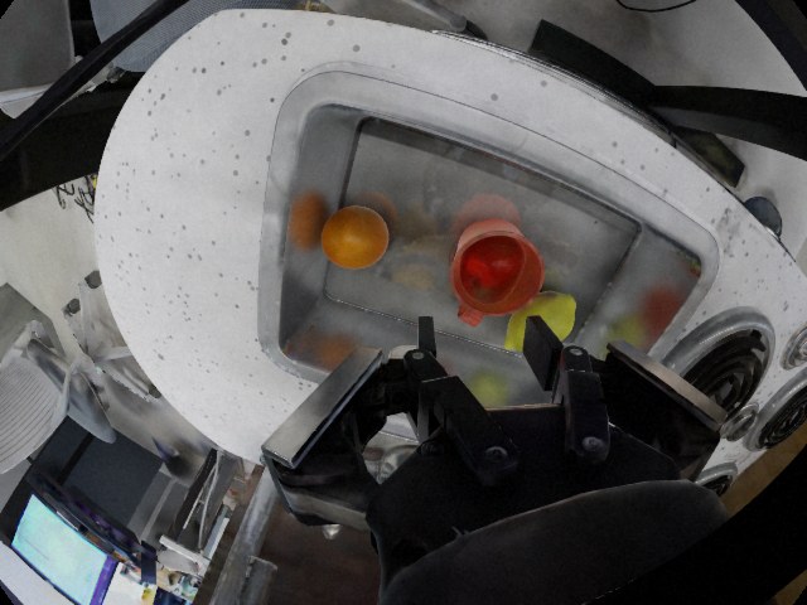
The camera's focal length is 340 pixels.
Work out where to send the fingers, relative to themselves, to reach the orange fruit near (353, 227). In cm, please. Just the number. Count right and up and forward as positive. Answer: -6.9, 4.3, 4.3
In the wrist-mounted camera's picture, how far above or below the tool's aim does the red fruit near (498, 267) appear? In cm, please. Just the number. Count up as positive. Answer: 2.6
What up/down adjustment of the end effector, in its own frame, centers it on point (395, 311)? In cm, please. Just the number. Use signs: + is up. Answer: -3.1
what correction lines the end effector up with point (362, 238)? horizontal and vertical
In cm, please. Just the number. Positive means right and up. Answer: -6.4, 3.6
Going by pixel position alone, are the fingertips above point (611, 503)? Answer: yes
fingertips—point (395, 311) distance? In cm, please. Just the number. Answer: 10.6
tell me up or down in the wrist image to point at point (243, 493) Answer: down
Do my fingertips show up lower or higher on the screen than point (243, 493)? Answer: higher
